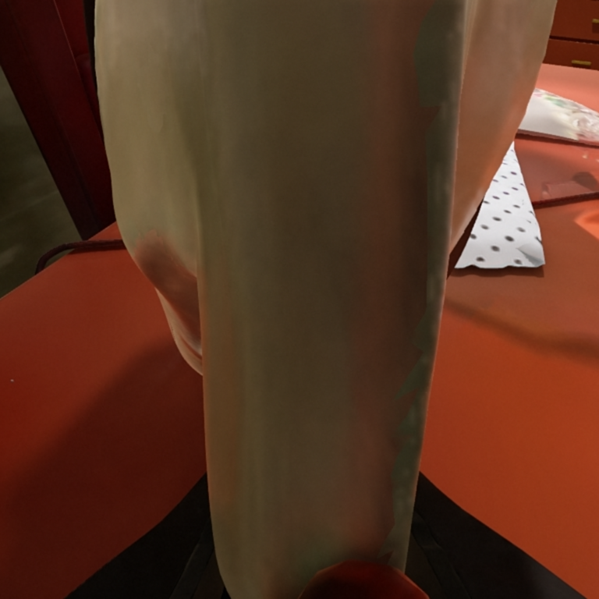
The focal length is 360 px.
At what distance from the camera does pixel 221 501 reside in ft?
0.12

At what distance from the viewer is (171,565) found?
0.05 metres

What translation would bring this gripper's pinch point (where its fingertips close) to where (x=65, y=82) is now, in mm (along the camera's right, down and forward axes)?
(-198, -221, 202)

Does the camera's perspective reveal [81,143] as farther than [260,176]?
Yes

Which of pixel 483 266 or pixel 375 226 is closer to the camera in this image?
pixel 375 226

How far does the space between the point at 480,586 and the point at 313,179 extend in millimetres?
49

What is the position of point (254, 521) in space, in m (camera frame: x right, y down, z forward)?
(-0.004, 0.019, 0.030)

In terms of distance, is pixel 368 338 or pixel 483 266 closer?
pixel 368 338

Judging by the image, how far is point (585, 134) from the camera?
0.51 m

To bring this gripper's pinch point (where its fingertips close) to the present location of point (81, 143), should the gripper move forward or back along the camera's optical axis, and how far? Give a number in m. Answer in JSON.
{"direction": "forward", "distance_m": 0.232}

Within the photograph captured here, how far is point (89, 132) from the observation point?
329 mm

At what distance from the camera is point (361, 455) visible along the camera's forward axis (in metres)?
0.03

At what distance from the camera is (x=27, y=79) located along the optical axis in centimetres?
28.3

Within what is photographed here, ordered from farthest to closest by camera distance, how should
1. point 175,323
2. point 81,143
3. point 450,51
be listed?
point 81,143 → point 175,323 → point 450,51

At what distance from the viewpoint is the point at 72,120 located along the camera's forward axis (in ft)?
1.02

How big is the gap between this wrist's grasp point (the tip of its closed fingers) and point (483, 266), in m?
0.26

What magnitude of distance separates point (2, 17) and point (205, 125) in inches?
14.27

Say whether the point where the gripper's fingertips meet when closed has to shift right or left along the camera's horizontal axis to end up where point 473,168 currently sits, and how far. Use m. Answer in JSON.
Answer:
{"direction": "right", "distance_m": 0.025}

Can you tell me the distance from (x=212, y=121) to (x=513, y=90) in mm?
45

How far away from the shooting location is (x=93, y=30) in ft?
0.21

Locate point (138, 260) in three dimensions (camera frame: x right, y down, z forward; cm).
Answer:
(-3.0, -0.7, 6.7)

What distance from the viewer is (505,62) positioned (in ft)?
0.13

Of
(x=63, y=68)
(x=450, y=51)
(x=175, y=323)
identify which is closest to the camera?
(x=450, y=51)

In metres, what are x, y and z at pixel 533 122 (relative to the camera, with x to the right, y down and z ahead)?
(0.344, -0.260, 0.524)
